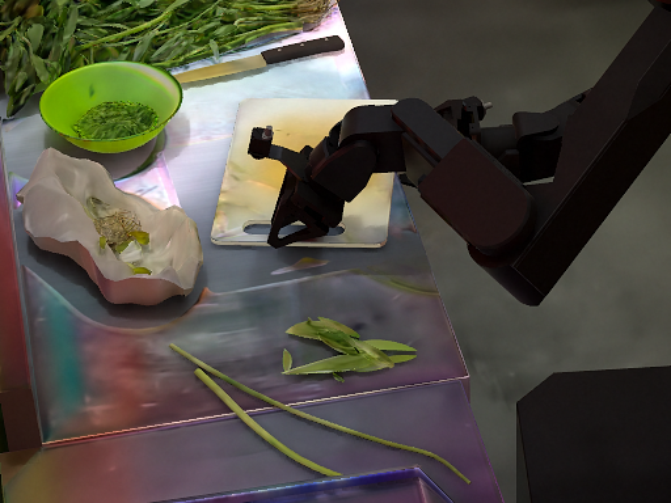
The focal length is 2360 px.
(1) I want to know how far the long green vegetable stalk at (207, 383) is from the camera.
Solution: 2.62 m
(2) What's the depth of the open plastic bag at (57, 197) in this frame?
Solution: 2.81 m
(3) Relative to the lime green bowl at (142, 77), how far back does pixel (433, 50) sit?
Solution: 1.66 m
